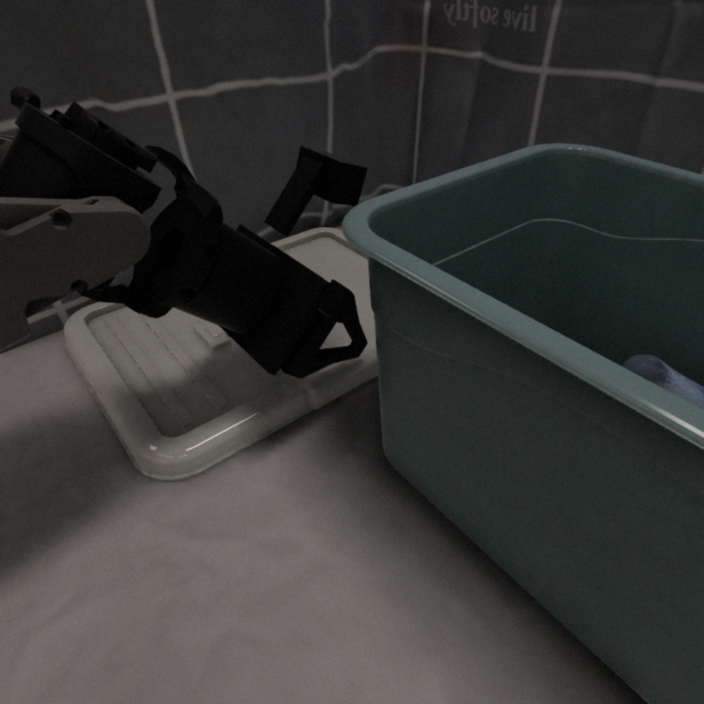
* **depth reading for the spot at pixel [665, 501]:** 174 mm
* **the spot at pixel [613, 533] z distance from camera:** 202 mm
* **the spot at pixel [651, 431] vs the spot at pixel [432, 338] nearer:** the spot at pixel [651, 431]
* **point-to-point distance the spot at pixel [40, 244]–the spot at pixel [175, 664]:** 213 mm
